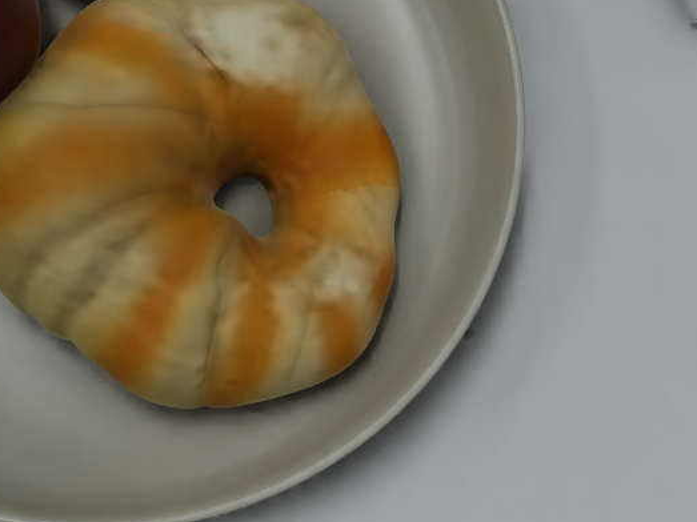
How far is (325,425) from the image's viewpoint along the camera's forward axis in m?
0.434

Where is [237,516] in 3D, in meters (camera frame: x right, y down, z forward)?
(-0.028, 0.064, 0.436)

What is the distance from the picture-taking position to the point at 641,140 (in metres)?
0.472

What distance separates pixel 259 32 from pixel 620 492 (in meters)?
0.149

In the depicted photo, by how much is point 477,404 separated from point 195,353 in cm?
8.5

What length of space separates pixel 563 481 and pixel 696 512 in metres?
0.036

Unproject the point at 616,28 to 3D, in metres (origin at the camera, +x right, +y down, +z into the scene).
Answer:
(0.073, -0.064, 0.478)

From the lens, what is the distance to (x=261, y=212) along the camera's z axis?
449 mm

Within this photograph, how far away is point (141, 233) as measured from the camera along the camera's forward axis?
1.311 ft

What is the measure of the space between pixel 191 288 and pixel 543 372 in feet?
0.345

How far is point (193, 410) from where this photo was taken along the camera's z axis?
1.429ft

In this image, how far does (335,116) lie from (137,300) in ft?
0.243

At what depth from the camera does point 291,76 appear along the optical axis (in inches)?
16.81

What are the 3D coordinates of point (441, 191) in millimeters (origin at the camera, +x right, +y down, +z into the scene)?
(24, -18, 454)

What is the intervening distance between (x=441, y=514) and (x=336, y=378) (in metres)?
0.044

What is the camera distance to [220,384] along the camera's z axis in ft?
1.350

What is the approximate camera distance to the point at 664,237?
0.467 meters

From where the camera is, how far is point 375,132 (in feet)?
1.454
